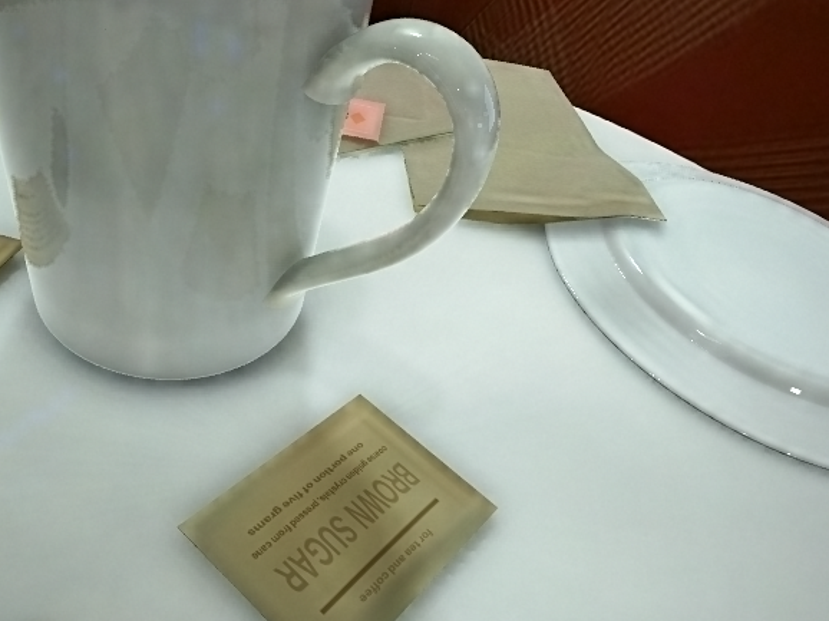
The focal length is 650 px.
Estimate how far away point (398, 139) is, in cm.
30.6
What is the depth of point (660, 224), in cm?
28.1
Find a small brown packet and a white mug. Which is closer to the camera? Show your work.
Small brown packet: at (354, 538), depth ≈ 15.9 cm
White mug: at (138, 124), depth ≈ 12.5 cm
Comparison: 12.5 < 15.9
Closer to the camera: white mug
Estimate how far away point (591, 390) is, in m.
0.217
